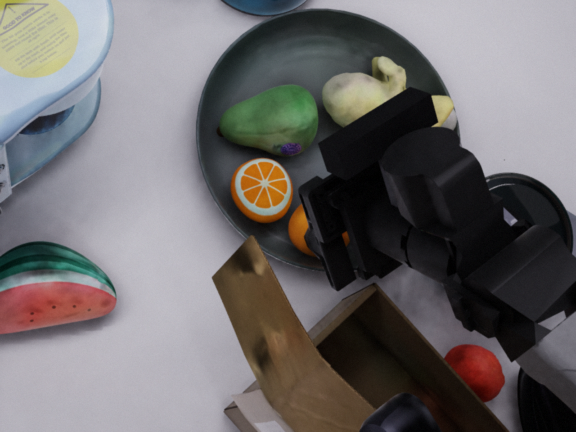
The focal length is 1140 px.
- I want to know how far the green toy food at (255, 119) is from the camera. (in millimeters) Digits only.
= 1012
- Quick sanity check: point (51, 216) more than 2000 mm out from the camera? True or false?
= false
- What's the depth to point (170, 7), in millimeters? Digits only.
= 1072
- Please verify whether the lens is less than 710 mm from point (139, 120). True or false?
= false
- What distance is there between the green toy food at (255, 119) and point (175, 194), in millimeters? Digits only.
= 102
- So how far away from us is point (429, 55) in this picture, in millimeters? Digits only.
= 1115
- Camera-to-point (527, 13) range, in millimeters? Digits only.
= 1145
